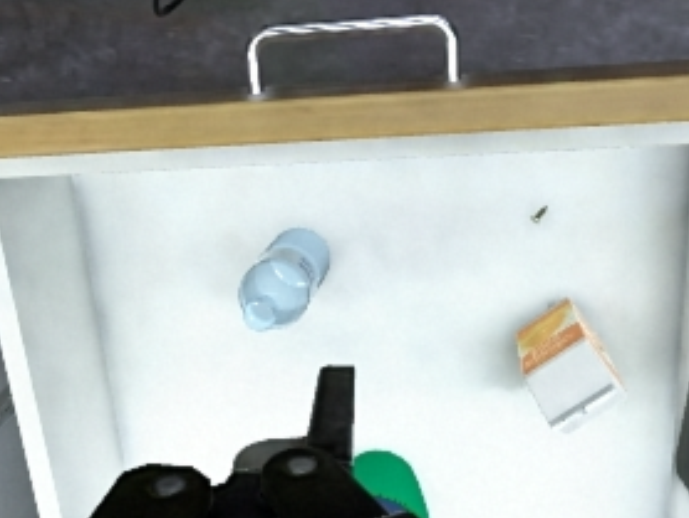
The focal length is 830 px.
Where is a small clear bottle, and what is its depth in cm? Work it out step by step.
Pixel: (286, 259)
Edge pixels: (258, 260), (309, 302)
Span in pixels = sqrt((309 - 258)**2 + (302 - 260)**2) = 66 px
Physical span ~ 3.4 cm
Distance = focal length * physical span / span in pixels = 830 * 3.4 / 66 = 42.8 cm
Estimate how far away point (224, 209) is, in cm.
50.4
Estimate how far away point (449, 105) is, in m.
0.35
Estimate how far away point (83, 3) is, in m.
1.16
